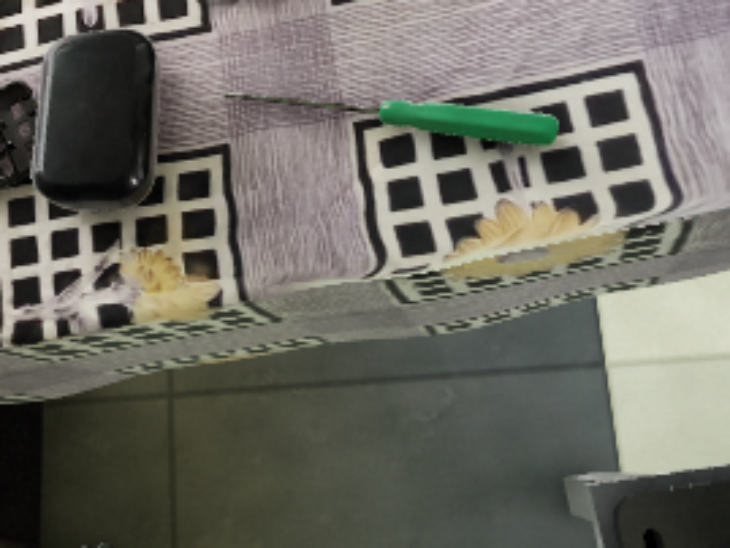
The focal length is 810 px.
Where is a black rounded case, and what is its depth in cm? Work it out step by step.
Location: (118, 155)
Endpoints: (92, 211), (101, 30)
Apparent size = √((101 - 92)² + (211 - 30)²) = 181 px
Actual size ≈ 8.4 cm
Depth = focal length · actual size / apparent size = 810 · 8.4 / 181 = 37.6 cm
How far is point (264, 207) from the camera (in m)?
0.367
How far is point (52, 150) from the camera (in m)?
0.370
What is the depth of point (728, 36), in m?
0.335
